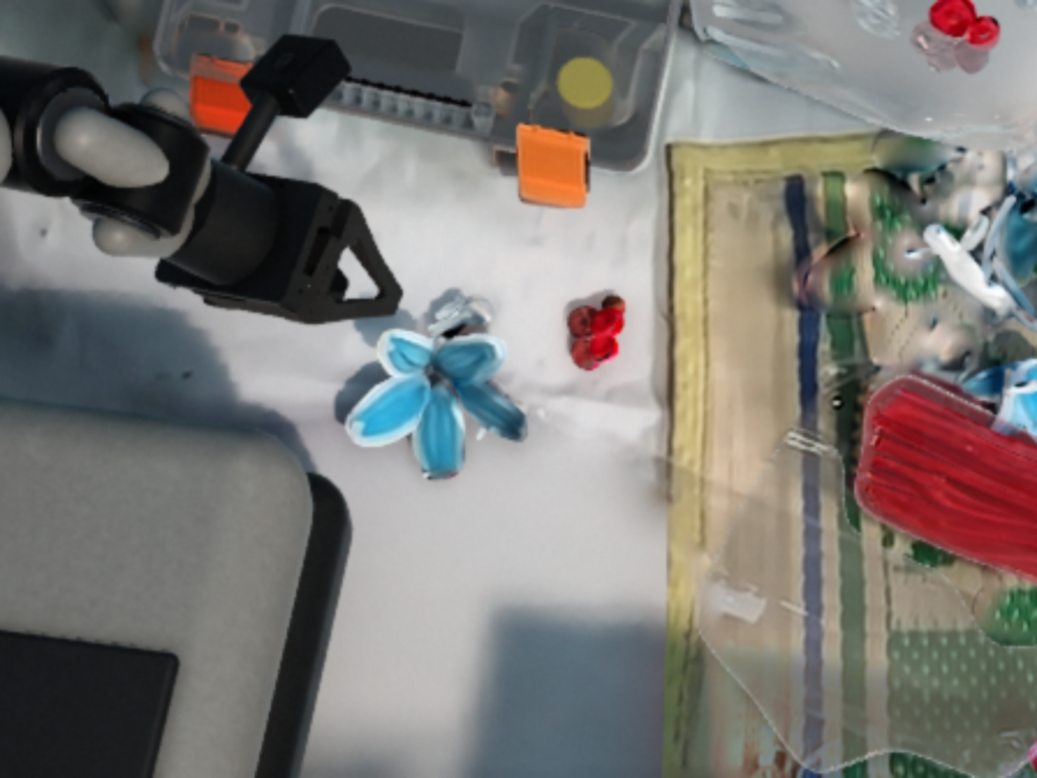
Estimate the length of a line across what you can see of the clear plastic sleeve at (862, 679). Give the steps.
Physical size ≈ 13.1 cm
Edges: (800, 761), (943, 574)
Size in pixels = sqrt((943 - 800)^2 + (761 - 574)^2) = 235 px
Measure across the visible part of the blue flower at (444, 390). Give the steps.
Physical size ≈ 9.3 cm
Edges: (349, 437), (504, 362)
Size in pixels = sqrt((504 - 349)^2 + (437 - 362)^2) = 172 px
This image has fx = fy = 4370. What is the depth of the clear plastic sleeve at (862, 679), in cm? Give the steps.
Depth = focal length * physical size / size in pixels = 4370 * 13.1 / 235 = 243.6 cm
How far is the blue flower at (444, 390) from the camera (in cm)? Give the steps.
Depth = focal length * physical size / size in pixels = 4370 * 9.3 / 172 = 236.3 cm
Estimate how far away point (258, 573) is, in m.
2.211
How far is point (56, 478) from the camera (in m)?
2.219
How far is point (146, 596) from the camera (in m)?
2.191
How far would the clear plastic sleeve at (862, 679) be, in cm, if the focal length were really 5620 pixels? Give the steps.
Depth = focal length * physical size / size in pixels = 5620 * 13.1 / 235 = 313.3 cm
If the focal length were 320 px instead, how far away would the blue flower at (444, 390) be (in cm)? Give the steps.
Depth = focal length * physical size / size in pixels = 320 * 9.3 / 172 = 17.3 cm
